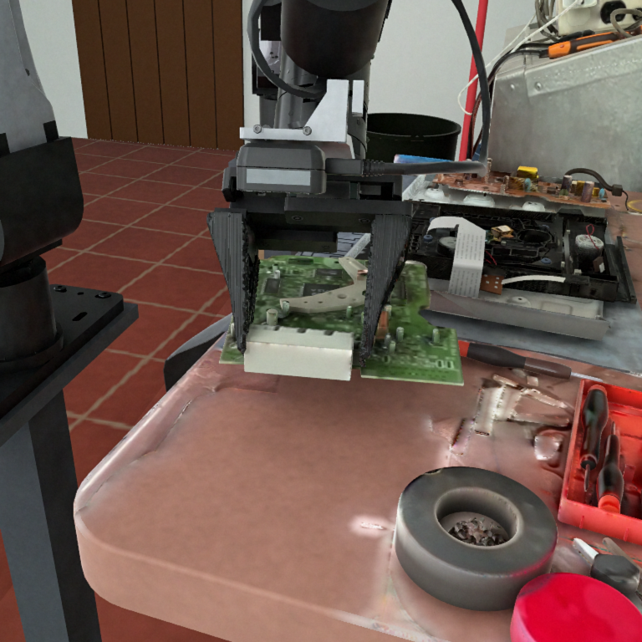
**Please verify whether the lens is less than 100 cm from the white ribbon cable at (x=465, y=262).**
Yes.

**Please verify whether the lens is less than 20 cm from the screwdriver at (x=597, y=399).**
No.

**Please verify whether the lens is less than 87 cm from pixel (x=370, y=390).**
Yes.

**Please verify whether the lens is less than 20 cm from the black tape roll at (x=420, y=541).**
No.

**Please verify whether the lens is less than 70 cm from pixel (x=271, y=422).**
Yes.

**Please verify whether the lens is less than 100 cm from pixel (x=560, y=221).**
Yes.

